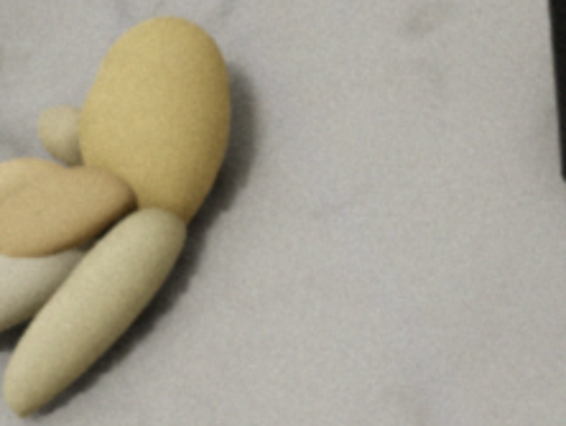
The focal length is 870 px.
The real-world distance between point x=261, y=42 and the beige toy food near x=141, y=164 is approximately 0.084 m.
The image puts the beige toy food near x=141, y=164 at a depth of 0.233 m.
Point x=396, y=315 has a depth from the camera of 0.213 m.
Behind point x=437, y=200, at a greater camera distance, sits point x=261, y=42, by 0.065 m.
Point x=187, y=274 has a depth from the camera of 0.243 m.
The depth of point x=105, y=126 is 0.236 m.
